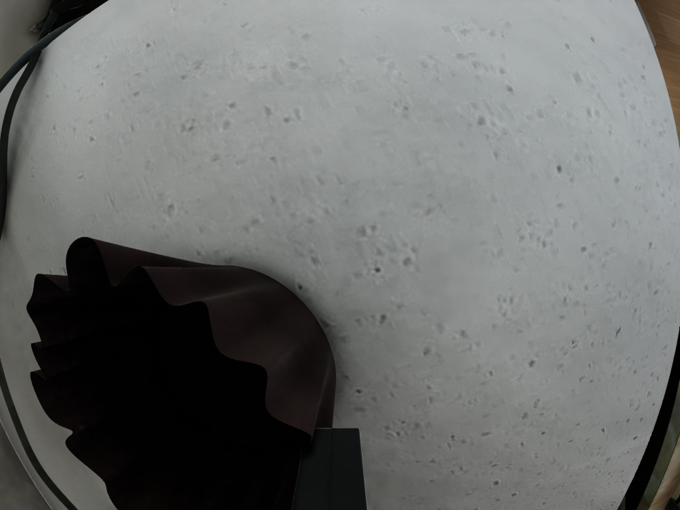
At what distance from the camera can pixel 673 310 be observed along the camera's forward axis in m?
0.105

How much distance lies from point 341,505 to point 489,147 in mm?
122

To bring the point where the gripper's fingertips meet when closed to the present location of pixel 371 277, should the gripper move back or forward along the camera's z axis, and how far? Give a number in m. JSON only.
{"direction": "forward", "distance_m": 0.054}

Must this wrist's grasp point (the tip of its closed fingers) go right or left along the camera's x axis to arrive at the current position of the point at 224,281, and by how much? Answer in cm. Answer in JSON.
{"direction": "left", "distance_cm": 3.3}

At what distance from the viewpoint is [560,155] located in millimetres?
107

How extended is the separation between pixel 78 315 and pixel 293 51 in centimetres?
13.3

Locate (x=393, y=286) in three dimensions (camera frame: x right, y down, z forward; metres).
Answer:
(0.020, 0.012, 0.122)

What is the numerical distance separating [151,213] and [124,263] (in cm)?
6.8

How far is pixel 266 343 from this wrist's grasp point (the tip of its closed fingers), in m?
0.033

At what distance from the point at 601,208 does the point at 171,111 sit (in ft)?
0.644

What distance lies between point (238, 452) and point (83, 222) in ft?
0.480

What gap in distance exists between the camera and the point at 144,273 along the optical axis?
0.071 m

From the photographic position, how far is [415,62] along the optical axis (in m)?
0.110

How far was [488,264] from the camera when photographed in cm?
11.7

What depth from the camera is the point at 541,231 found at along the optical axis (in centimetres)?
11.2

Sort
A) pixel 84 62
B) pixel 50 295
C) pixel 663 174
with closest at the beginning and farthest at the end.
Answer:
pixel 50 295, pixel 663 174, pixel 84 62

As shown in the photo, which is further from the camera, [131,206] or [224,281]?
[131,206]

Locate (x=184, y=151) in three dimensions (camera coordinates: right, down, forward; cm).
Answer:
(-6.8, -4.6, 12.6)

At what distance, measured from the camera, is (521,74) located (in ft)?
0.343

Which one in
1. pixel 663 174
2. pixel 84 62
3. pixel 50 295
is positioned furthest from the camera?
pixel 84 62

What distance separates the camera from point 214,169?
12.5 centimetres

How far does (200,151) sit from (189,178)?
0.013 m

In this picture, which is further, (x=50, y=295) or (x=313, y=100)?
(x=313, y=100)

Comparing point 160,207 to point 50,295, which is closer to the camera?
point 50,295

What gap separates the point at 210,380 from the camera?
13.5 cm

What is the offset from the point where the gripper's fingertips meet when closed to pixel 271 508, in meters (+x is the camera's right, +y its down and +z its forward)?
(-0.024, 0.046, 0.025)

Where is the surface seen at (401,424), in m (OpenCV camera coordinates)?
(0.028, 0.076, 0.130)
